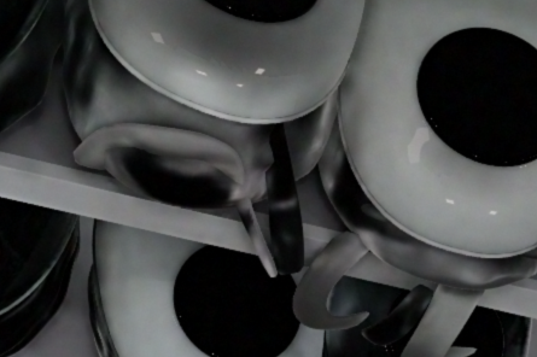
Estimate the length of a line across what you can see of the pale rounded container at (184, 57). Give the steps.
True size: about 32.7 cm
Edges: (62, 29), (337, 93)
Size in the image = sqrt((337 - 62)^2 + (93 - 29)^2) = 282 px
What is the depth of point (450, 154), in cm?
119.0
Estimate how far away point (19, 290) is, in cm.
141.9
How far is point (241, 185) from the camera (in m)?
1.189
